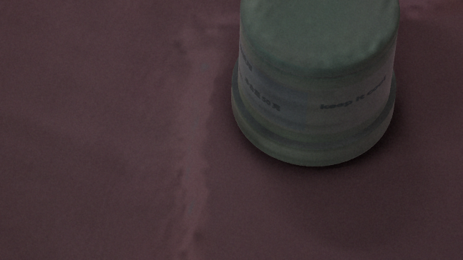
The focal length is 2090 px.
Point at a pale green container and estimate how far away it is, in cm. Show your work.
Position in the image: (364, 112)
Edge pixels: (231, 89), (394, 102)
Apparent size = sqrt((394 - 231)^2 + (102 - 89)^2) = 164 px
Physical size: about 5.3 cm
Depth = focal length * physical size / apparent size = 2090 * 5.3 / 164 = 67.5 cm
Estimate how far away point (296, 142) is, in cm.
66.2
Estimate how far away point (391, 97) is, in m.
0.673
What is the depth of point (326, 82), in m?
0.636
